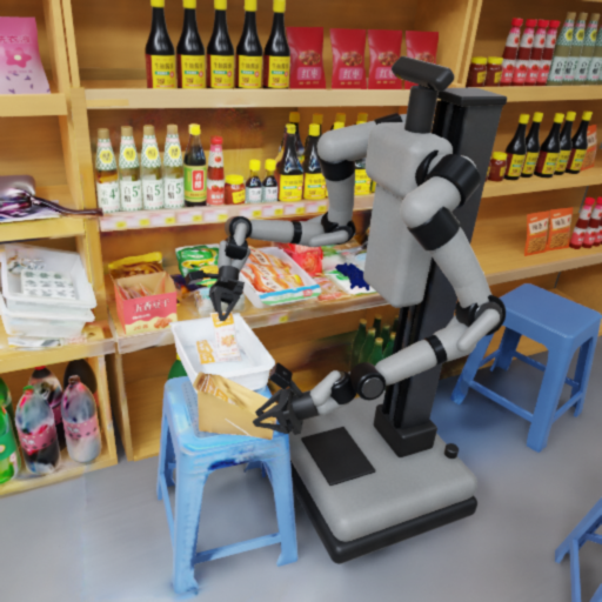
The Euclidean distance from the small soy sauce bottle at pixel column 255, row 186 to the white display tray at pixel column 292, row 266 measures 0.4 metres.
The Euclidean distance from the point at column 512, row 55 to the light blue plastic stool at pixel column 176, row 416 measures 1.6 metres.
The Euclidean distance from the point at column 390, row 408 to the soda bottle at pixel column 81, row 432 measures 0.9 metres.
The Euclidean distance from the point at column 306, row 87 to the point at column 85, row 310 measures 0.9 metres.
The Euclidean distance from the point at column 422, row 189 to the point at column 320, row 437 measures 0.9 metres.
